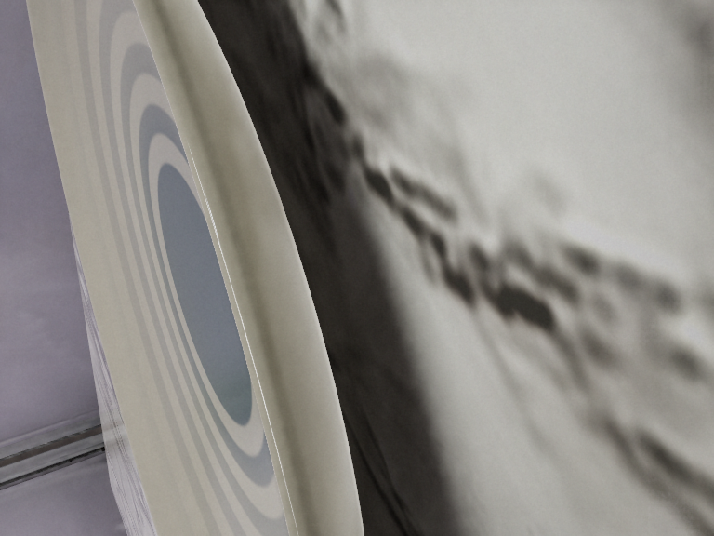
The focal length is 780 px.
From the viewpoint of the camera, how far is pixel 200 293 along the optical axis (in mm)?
173

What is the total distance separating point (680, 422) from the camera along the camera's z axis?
0.210 feet

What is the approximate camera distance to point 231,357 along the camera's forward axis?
6.42 inches

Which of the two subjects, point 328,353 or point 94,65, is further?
point 94,65

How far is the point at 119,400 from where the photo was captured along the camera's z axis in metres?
0.243

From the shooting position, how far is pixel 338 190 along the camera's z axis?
4.34 inches

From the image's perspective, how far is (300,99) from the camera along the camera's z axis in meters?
0.113

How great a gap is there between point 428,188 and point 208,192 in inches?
0.96

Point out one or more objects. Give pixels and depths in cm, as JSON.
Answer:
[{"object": "round plate", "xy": [173, 341], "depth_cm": 21.2}]

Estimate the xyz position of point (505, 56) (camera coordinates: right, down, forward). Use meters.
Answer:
(0.013, -0.019, 0.071)

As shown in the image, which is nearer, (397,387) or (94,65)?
(397,387)

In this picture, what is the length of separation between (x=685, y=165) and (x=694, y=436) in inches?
0.87

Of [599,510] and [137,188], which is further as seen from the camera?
[137,188]

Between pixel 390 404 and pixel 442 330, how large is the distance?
0.078 ft

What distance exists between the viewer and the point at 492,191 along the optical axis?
0.257 ft

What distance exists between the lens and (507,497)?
92 mm

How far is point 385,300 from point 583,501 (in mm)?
39

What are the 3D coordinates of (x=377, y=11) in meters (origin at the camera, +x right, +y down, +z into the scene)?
(0.002, -0.029, 0.088)
